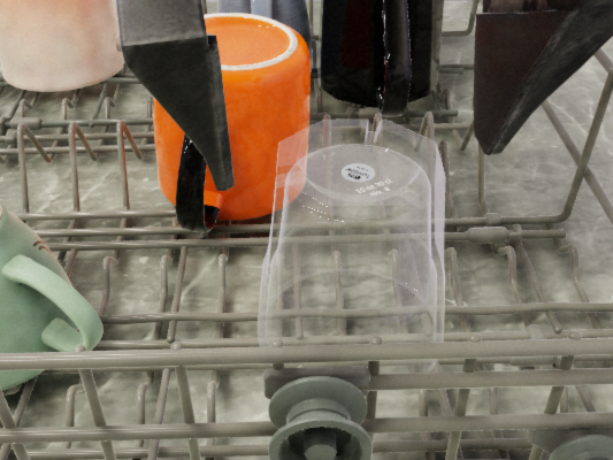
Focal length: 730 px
Operator: What's the depth of the dark wire dish rack located at (298, 428) in this frame? I need it in centimetres. No need to be exact.
Robot: 20
Operator: What's the z-distance of pixel (29, 173) from the camera? I need it in centimetres. No need to be exact.
Robot: 46
Operator: distance camera pixel (482, 365)
I need it in centimetres. No need to be exact.
Robot: 33
Operator: Work out how far pixel (537, 335) is from the camera's viewpoint. I need it in centimetres. No need to be exact.
Robot: 33
Operator: For this image, determine the depth of pixel (83, 106). I need it in centimetres. No need to be exact.
Robot: 52
Operator: Determine the distance from the dark wire dish rack located at (298, 428) to pixel (29, 173). I need it in centimetres. No need to be exact.
Robot: 32
